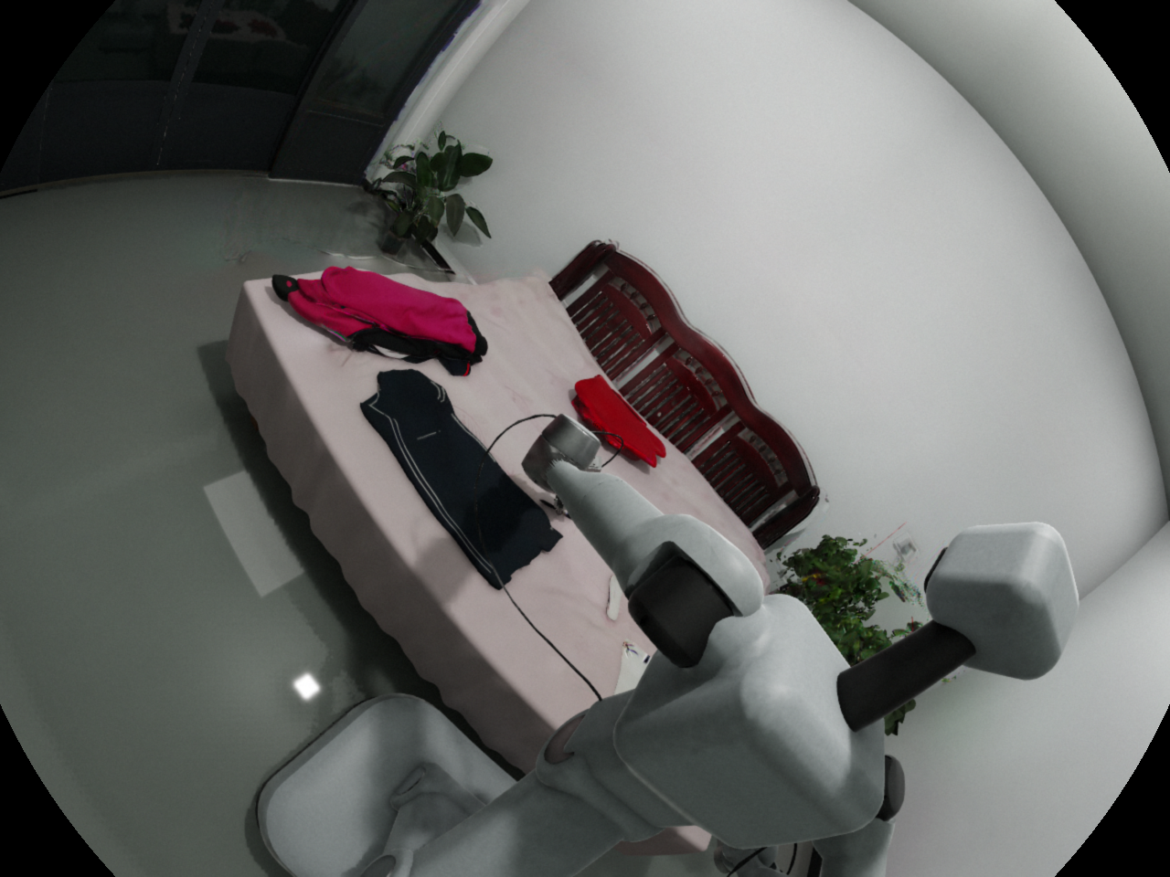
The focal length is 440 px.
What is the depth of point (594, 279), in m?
2.27
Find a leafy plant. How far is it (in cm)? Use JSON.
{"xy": [817, 568], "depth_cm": 157.7}
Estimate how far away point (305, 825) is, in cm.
52.4
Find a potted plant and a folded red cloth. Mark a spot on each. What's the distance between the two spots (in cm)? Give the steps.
Potted plant: pixel (400, 232), depth ≈ 214.4 cm
Folded red cloth: pixel (639, 440), depth ≈ 174.5 cm
Difference in the image plane ≈ 170.1 cm
Depth difference = 214.4 - 174.5 = 39.9 cm
Distance = √(difference in the image plane² + depth difference²) = √(170.1² + 39.9²) = 174.7 cm
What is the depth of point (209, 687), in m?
0.72
